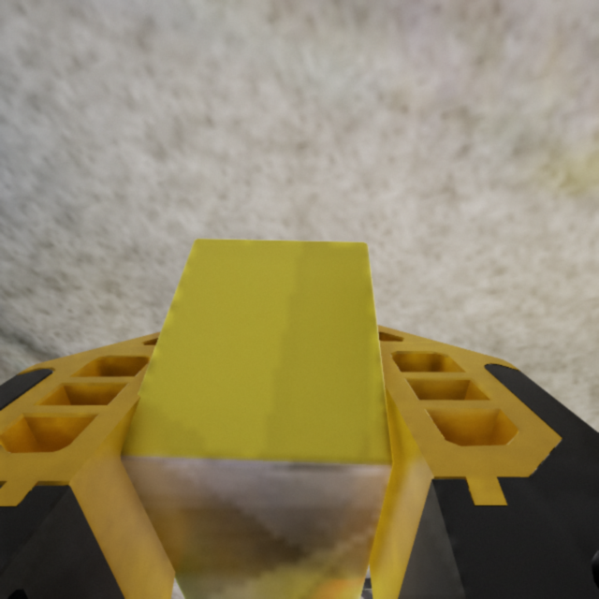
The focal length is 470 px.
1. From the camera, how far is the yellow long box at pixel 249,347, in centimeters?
~8 cm
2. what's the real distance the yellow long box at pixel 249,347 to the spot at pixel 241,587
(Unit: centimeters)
~6 cm
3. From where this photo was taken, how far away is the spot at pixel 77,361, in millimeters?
~89 mm
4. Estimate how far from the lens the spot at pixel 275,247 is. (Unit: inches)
~4 in
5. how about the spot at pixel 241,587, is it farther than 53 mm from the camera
yes
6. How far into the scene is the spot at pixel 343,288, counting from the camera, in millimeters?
~94 mm
